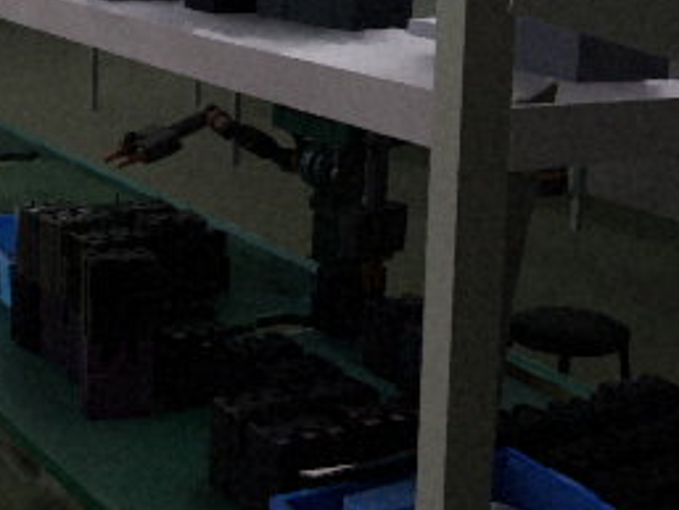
What's the distance from my viewpoint to the surface at (143, 331)? Give it in m. Roughly is fine. Reply in plain English.
Looks like 2.2 m.
What's the depth of the surface at (379, 11) in this frame? Give it in m. Roughly is fine. Reply in plain English.
Looks like 1.6 m.
Tell which is farther away: the surface at (11, 207) or the surface at (624, 479). Reply in plain English.
The surface at (11, 207) is the farther one.
Work out how far the surface at (363, 294) is from the camera's viewpoint. Give it in m. Roughly is fine. Reply in plain English.
Maybe 2.6 m.
